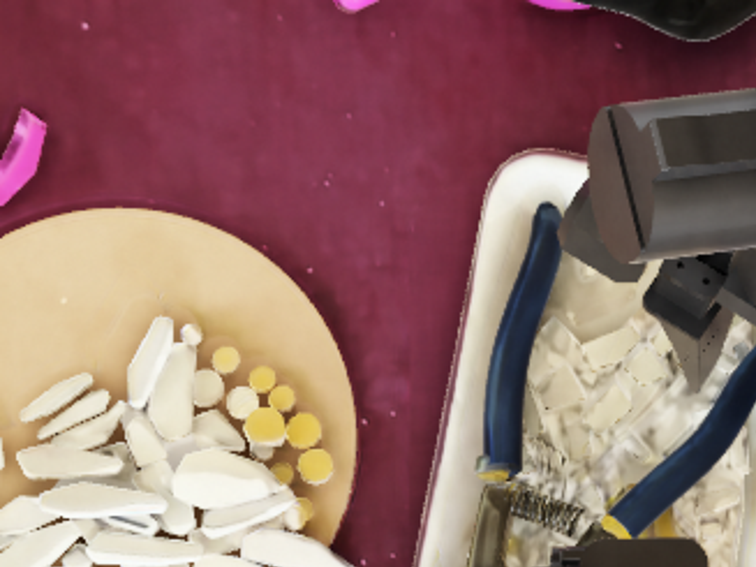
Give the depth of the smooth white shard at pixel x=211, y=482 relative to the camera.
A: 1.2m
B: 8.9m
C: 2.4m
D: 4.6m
A
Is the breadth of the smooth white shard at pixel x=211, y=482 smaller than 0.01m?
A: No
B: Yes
A
